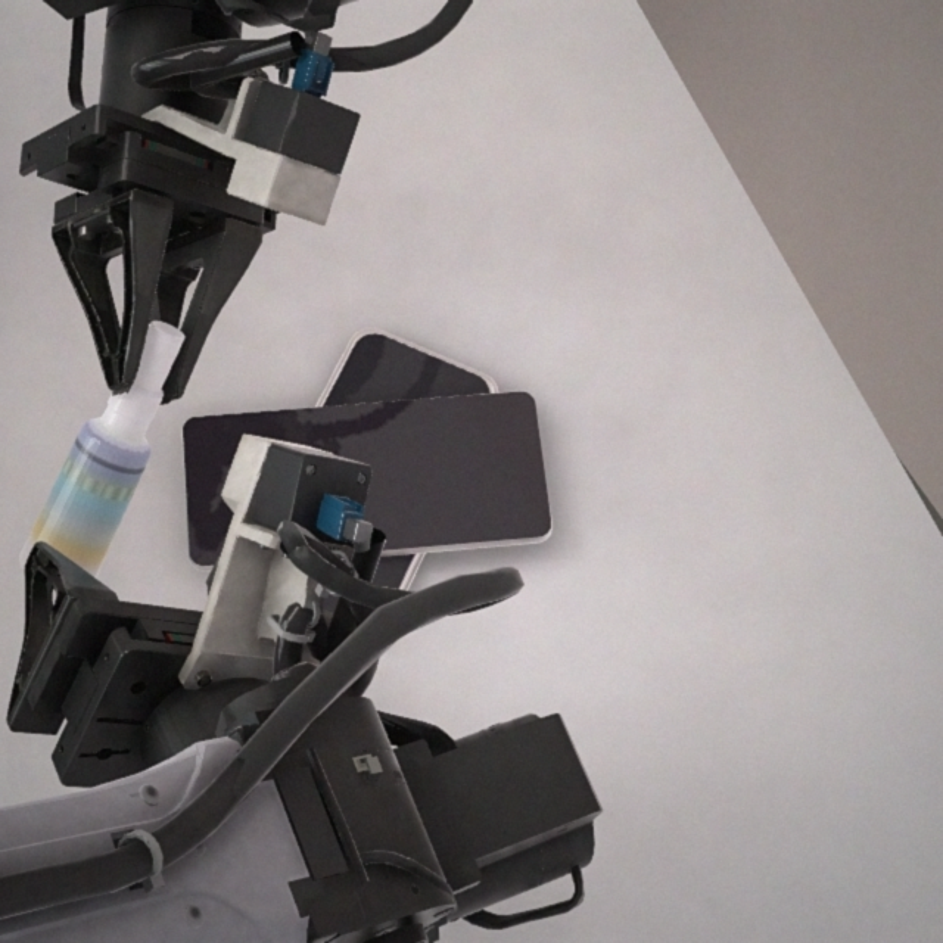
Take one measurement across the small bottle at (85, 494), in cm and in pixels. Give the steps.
Real span ≈ 3.1 cm
Edge pixels: (56, 481), (125, 512)
Apparent span = √((125 - 56)² + (512 - 481)²) = 76 px
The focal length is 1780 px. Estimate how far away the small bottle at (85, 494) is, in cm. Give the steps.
Distance from the camera = focal length × real span / apparent span = 1780 × 3.1 / 76 = 72.6 cm
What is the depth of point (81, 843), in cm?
43.2
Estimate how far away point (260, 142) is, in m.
0.661
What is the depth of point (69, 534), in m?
0.727
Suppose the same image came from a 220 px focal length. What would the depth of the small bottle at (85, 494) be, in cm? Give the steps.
Distance from the camera = focal length × real span / apparent span = 220 × 3.1 / 76 = 9.0 cm
